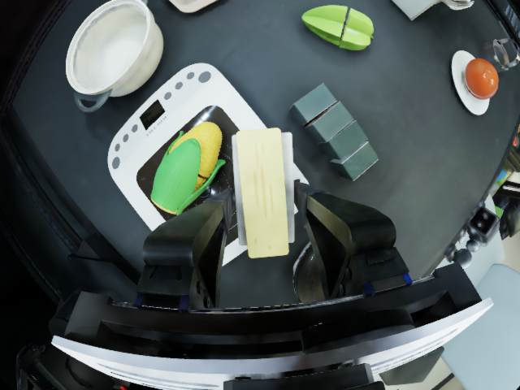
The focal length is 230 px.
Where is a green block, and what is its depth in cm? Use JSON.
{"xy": [351, 138], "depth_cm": 19.0}
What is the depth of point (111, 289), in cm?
21.7
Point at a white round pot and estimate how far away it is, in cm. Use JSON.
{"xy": [95, 52], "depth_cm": 19.0}
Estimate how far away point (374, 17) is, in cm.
19.4
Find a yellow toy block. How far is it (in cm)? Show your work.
Location: (259, 237)
Opposite edges: (258, 129), (268, 256)
Apparent size = √((268 - 258)² + (256 - 129)²) = 127 px
Real size ≈ 7.5 cm
Distance from the camera = focal length · real size / apparent size = 230 · 7.5 / 127 = 13.6 cm
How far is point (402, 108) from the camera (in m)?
0.217
